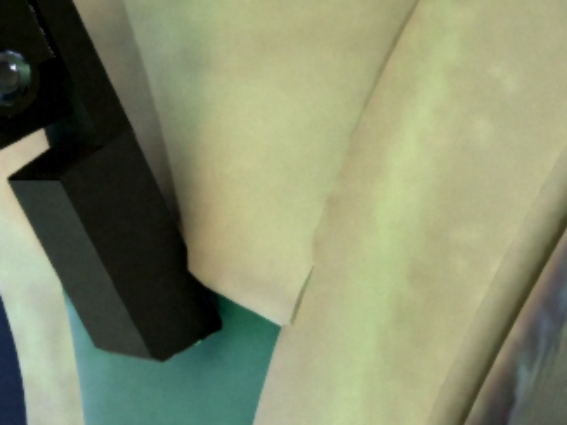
(1) The point at (x=181, y=346) is how far from the camera, in m?
Solution: 0.228 m.
(2) The point at (x=280, y=146) is how far from the camera, in m?
Solution: 0.218 m.
(3) The point at (x=148, y=372) is how far from the camera, in m?
Solution: 0.247 m.
(4) The point at (x=68, y=337) is how far from the camera, in m?
Solution: 0.322 m.
(5) The point at (x=260, y=294) is how far from the camera, in m?
Solution: 0.215 m.
